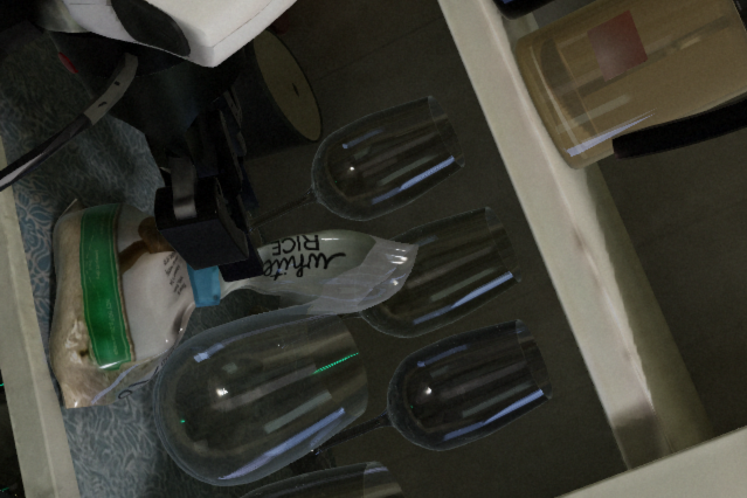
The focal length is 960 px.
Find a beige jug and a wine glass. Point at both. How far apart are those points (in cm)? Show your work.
Beige jug: pixel (658, 87), depth ~ 44.7 cm
Wine glass: pixel (283, 392), depth ~ 52.7 cm
Difference across the image ~ 24.6 cm
Depth difference = 52.7 - 44.7 = 8.0 cm
Straight-line distance = sqrt(difference across the image**2 + depth difference**2) = sqrt(24.6**2 + 8.0**2) = 25.9 cm
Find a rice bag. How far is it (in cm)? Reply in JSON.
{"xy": [96, 255], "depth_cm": 52.4}
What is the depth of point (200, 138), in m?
0.420
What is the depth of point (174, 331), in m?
0.520
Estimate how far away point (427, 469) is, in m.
0.739
